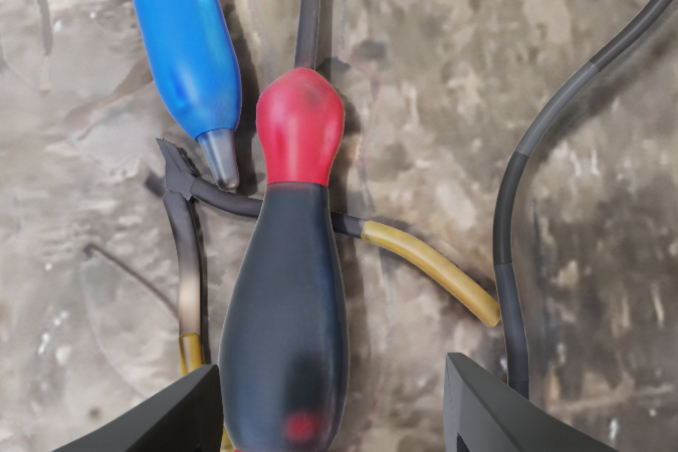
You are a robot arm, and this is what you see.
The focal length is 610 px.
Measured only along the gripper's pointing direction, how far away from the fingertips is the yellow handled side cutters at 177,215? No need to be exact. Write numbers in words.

eight centimetres

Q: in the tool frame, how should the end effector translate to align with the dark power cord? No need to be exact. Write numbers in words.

right by eight centimetres / up by six centimetres

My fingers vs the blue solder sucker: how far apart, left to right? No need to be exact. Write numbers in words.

left by four centimetres

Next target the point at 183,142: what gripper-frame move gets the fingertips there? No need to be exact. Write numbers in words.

left by five centimetres / up by two centimetres / forward by ten centimetres

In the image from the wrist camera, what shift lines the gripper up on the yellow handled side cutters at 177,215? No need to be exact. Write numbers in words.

left by five centimetres / up by zero centimetres

